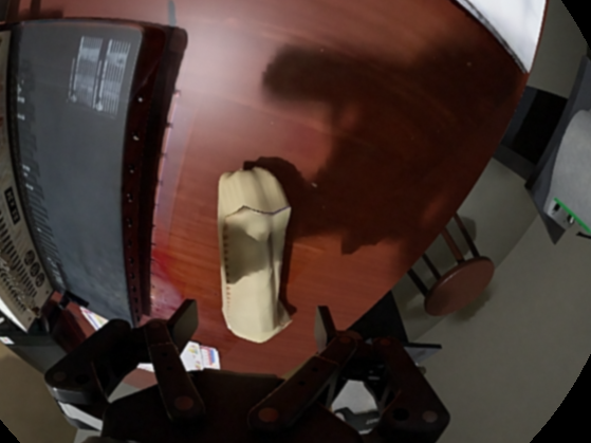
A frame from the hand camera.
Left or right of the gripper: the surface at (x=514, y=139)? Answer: Right
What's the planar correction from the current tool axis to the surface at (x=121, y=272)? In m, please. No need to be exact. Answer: 0.14m to the left, then 0.00m up
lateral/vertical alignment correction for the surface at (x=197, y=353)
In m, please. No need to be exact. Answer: 0.13m to the left, then 0.21m down
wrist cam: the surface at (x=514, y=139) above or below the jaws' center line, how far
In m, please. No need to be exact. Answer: 0.17m up
